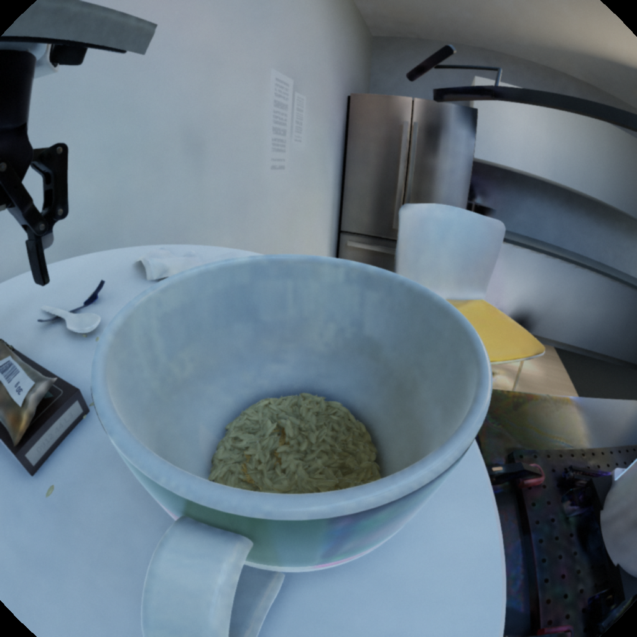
Q1. Which sits in front relative to the camera, the surface at [223, 339] or the surface at [463, 216]?
A1. the surface at [223, 339]

Q2. How far does the camera sit from the surface at [188, 364]? A rough figure will do. Say it as you would aloud.
A2. thirteen centimetres

Q3. Hey, which is nearer the camera, the surface at [488, 537] or the surface at [522, 333]?
A3. the surface at [488, 537]

Q4. is the surface at [83, 445] further away than 20 centimetres from cam
A4. no

Q5. What's the camera's distance to the surface at [173, 280]? A rough figure will do. Say it as you would aloud.
A5. eleven centimetres

